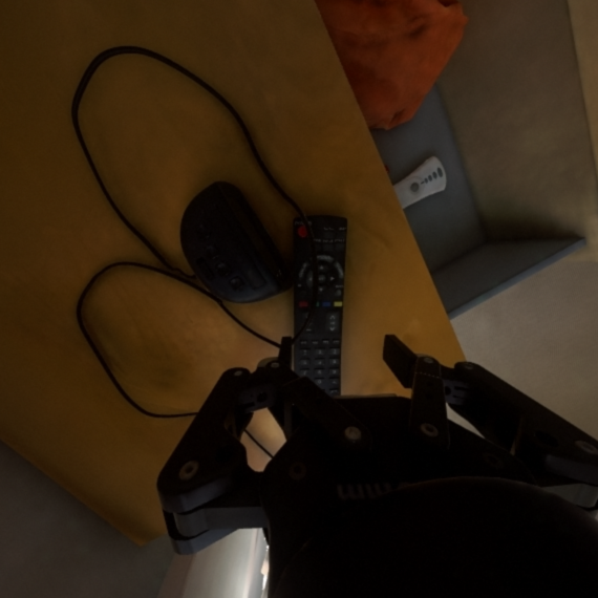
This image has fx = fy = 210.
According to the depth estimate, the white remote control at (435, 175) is 36.6 cm from the camera.
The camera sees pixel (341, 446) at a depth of 6.3 cm.
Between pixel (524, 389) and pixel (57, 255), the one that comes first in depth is pixel (57, 255).
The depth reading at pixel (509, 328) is 102.4 cm.
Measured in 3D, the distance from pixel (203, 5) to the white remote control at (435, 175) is 37.3 cm.
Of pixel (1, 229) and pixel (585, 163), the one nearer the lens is pixel (1, 229).
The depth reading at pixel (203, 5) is 16.7 cm.
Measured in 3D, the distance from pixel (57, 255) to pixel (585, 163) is 58.8 cm.
